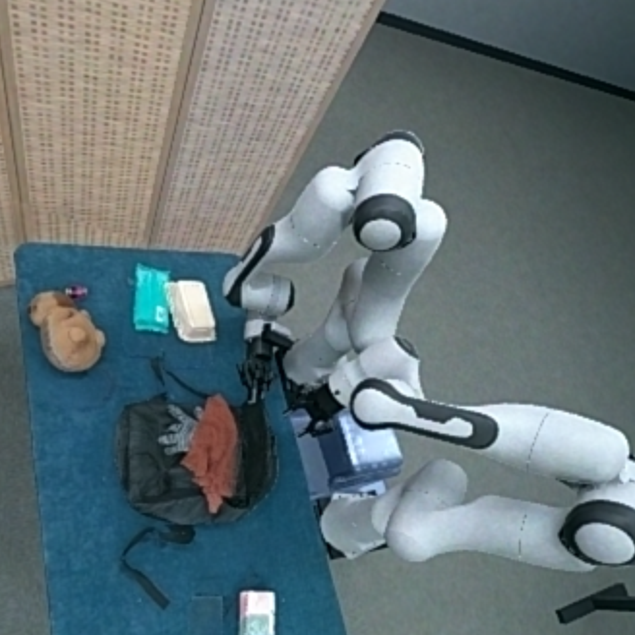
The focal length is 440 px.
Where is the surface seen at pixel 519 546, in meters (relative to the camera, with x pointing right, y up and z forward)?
(0.357, -0.425, 0.769)

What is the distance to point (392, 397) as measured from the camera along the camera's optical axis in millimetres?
815

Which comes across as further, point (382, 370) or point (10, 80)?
point (10, 80)

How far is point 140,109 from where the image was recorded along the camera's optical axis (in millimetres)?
1454

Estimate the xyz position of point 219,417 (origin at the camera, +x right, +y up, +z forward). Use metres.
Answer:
(-0.262, -0.283, 1.102)

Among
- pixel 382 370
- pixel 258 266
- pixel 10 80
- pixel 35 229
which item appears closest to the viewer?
pixel 382 370

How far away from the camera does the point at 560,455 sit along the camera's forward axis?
28.23 inches

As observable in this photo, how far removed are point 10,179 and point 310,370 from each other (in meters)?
1.15

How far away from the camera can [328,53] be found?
1.57 meters

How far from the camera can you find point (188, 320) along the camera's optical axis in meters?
1.21

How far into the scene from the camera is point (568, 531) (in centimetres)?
68.3

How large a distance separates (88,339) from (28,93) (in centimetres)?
74.1

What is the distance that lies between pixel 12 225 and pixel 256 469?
4.277 ft

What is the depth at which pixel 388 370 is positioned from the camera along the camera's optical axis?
0.92 meters

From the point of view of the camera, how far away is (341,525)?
107.0 centimetres

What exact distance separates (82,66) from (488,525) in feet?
4.88

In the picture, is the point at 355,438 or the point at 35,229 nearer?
the point at 355,438
